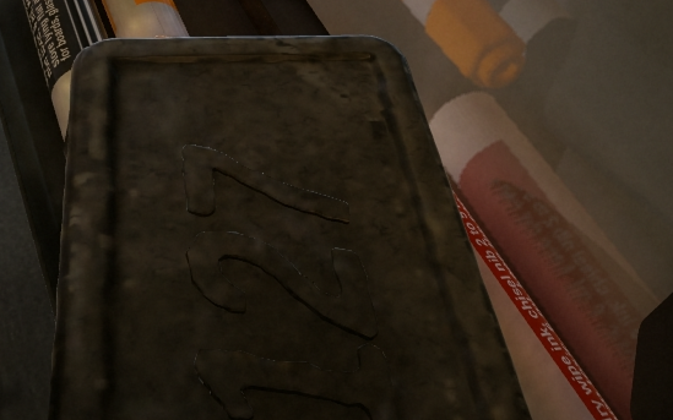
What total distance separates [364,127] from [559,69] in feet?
0.11

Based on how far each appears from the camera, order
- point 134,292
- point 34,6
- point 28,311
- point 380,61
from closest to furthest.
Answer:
point 134,292 → point 380,61 → point 34,6 → point 28,311

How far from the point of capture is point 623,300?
0.388 ft

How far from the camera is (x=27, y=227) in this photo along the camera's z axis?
1.26m

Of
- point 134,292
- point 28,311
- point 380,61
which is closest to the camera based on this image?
point 134,292

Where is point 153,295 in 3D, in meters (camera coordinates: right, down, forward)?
(-0.021, 0.010, 0.087)

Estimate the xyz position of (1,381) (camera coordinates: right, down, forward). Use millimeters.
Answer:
(-472, 242, 1079)

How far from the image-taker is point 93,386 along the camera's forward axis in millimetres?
79

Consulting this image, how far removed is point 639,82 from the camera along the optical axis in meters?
0.10

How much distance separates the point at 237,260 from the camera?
0.09 meters

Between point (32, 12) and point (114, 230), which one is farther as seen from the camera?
point (32, 12)

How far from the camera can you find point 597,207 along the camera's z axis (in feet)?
0.39

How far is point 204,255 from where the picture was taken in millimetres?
91

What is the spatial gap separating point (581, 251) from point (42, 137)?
124 mm

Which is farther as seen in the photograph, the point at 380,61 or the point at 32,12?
the point at 32,12

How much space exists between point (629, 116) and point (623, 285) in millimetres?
26

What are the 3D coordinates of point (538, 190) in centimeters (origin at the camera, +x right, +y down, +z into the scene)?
(3.4, -0.3, 13.1)

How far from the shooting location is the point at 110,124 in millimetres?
104

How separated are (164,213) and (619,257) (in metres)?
0.07

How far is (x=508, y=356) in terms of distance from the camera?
0.09m

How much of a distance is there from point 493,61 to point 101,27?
0.10m

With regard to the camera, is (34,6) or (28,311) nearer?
(34,6)

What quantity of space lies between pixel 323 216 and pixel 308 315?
1.5 cm
